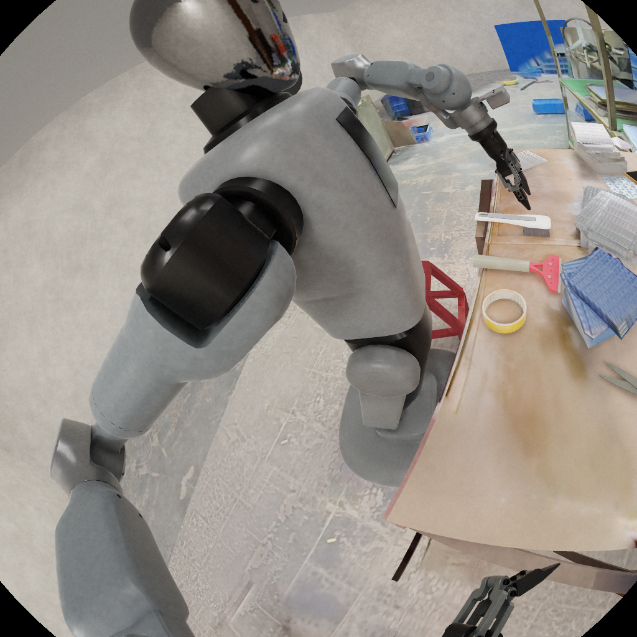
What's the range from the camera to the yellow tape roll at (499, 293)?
approx. 46.8 cm

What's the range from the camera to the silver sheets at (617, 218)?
approx. 35.4 cm

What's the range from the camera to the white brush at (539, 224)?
approx. 47.7 cm

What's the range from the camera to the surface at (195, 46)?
approx. 17.2 cm

